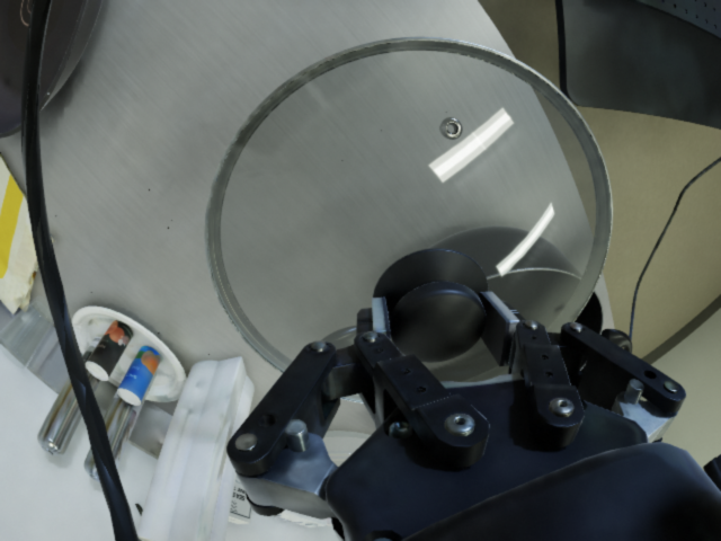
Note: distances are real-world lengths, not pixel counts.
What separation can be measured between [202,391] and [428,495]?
44.5 centimetres

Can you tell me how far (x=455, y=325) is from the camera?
14.0 cm

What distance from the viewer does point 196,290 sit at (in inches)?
15.23

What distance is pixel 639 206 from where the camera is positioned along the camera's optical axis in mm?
1290

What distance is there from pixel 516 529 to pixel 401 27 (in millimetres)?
315

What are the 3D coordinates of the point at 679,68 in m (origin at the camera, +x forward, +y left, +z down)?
(0.230, -0.411, -0.260)

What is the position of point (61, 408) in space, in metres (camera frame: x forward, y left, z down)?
(0.317, 0.432, 0.199)

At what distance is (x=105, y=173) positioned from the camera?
11.56 inches

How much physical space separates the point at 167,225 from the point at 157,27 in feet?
0.711

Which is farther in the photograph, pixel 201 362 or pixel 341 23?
pixel 201 362

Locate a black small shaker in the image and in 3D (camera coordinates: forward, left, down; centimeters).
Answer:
(98, 369), at (35.3, 36.5, 13.7)

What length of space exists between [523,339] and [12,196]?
0.601m

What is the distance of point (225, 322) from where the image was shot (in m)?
0.418

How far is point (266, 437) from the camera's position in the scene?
0.072 metres

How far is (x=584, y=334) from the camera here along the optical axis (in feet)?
0.348

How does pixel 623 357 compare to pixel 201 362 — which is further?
pixel 201 362

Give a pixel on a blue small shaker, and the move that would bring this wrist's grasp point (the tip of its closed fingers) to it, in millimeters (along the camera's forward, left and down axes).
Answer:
(143,373), offset (242, 357, 132)

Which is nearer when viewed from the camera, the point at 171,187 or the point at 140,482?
the point at 171,187

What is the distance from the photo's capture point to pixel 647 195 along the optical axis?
1.252m
